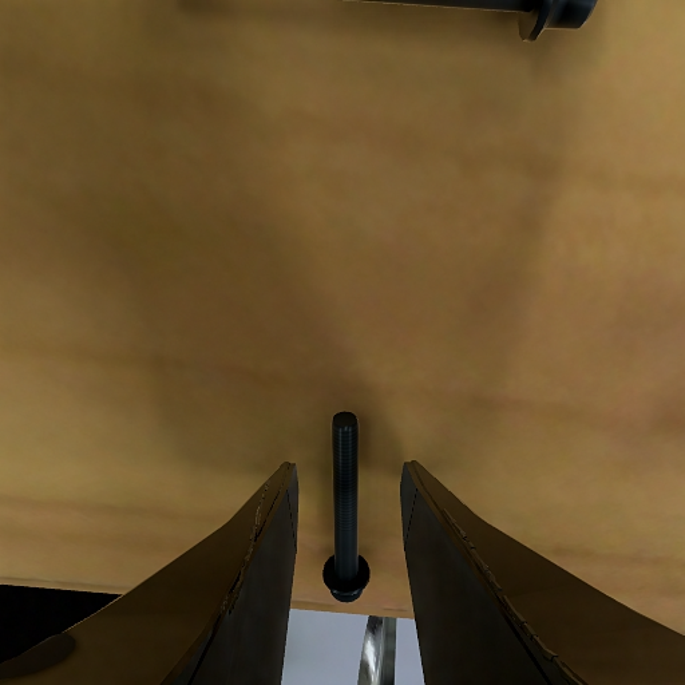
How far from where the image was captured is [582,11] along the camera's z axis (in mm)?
65

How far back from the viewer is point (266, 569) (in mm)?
76

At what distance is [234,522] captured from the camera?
0.254ft

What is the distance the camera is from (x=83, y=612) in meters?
0.180

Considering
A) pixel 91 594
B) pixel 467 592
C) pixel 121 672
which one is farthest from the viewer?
pixel 91 594

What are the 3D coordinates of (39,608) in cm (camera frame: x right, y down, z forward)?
(-10.2, 8.9, 17.8)

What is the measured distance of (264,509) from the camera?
0.083m

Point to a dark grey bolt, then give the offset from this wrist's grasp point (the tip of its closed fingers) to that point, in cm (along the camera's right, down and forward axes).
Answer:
[347, 579], offset (0.0, 3.5, 1.9)

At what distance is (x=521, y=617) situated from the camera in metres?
0.050

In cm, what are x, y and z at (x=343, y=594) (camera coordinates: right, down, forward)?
(0.0, 6.2, 13.0)

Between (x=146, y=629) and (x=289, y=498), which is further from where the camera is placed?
(x=289, y=498)

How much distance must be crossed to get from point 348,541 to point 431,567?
43mm

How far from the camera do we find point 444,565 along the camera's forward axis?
2.98 inches

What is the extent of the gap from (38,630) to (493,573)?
0.574 ft

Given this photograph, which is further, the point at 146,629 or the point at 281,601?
the point at 281,601

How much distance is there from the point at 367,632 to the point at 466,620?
258 millimetres

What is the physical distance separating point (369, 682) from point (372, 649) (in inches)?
0.74

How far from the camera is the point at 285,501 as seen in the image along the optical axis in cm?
9.4
